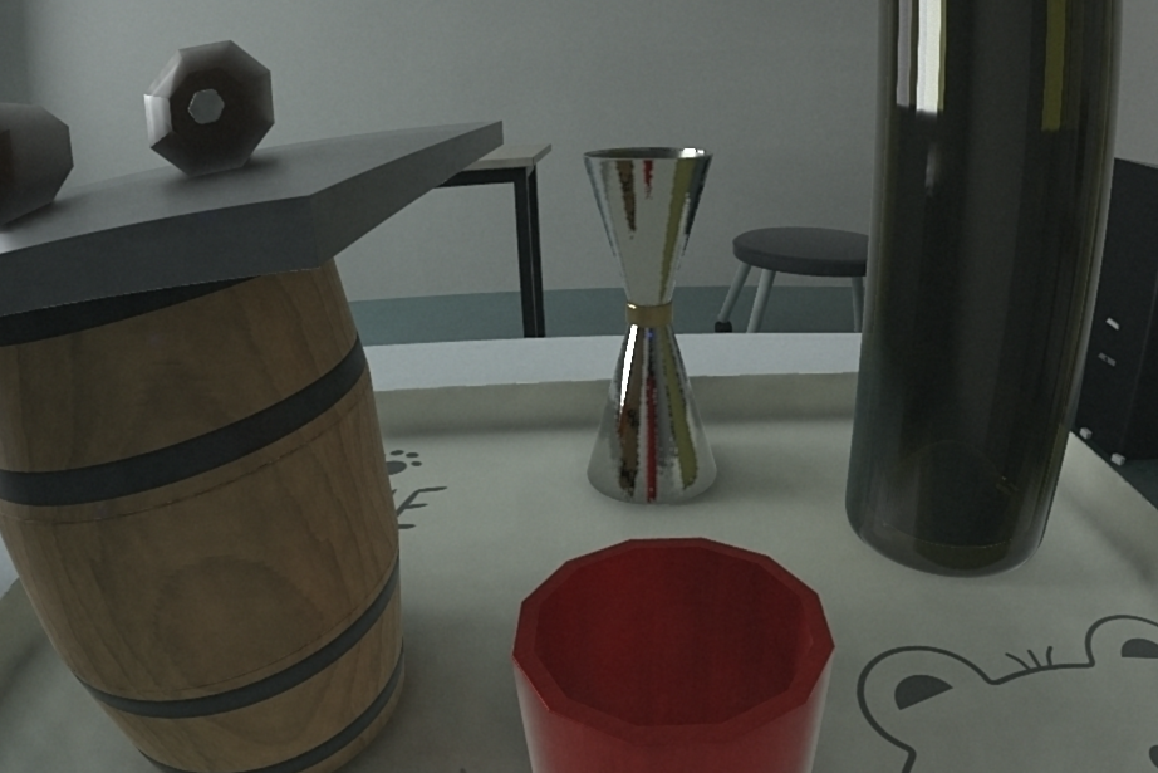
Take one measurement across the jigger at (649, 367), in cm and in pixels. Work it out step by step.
Physical size ≈ 12.3 cm
Edges: (647, 147), (651, 505)
Size in pixels = sqrt((651 - 647)^2 + (505 - 147)^2) = 358 px
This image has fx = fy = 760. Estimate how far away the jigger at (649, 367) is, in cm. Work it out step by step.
Distance = focal length * physical size / size in pixels = 760 * 12.3 / 358 = 26.1 cm
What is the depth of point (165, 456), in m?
0.103
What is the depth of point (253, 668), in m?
0.124
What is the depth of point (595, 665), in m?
0.126
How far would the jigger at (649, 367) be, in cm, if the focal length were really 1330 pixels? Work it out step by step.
Distance = focal length * physical size / size in pixels = 1330 * 12.3 / 358 = 45.7 cm
